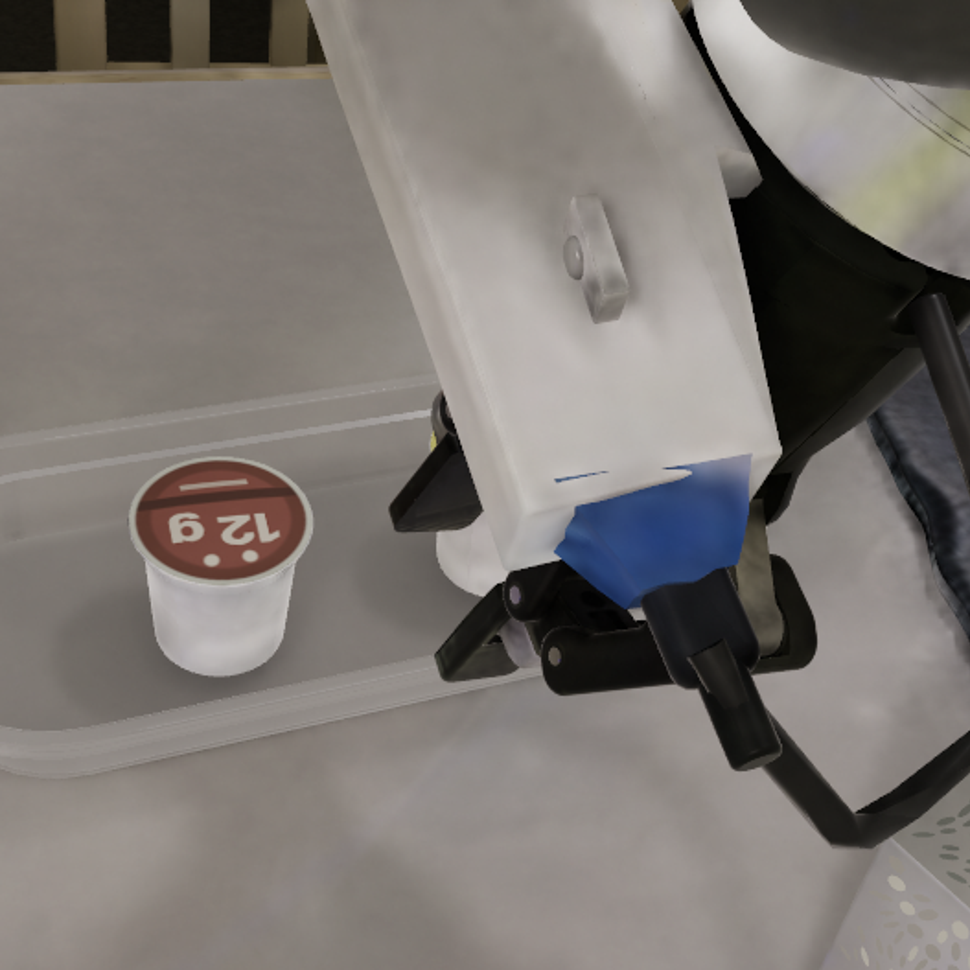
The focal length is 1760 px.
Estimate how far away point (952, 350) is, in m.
0.29
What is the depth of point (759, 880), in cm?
47.7
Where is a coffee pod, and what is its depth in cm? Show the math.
Pixel: (219, 621)
Endpoints: (204, 458), (257, 666)
Apparent size = sqrt((257 - 204)^2 + (666 - 458)^2) = 215 px
Real size ≈ 6.0 cm
Distance = focal length * real size / apparent size = 1760 * 6.0 / 215 = 49.1 cm
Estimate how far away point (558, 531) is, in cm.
23.0
